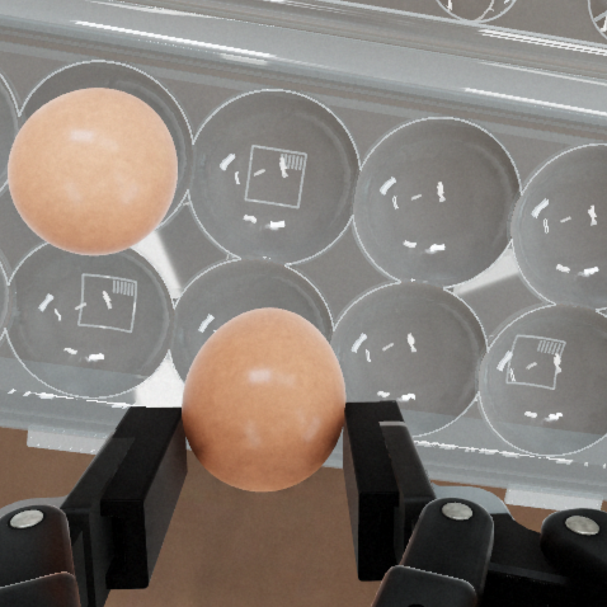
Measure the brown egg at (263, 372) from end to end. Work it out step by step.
Real size ≈ 4.4 cm
Endpoints: (263, 308), (263, 491)
Size in the image = 491 - 308 = 183 px
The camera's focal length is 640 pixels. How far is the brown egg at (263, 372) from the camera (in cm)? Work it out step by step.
Depth = focal length × real size / size in the image = 640 × 4.4 / 183 = 15.4 cm
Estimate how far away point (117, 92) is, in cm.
16.6
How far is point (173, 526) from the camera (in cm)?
22.5
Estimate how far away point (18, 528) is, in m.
0.101
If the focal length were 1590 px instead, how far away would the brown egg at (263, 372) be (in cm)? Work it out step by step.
Depth = focal length × real size / size in the image = 1590 × 4.4 / 183 = 38.2 cm
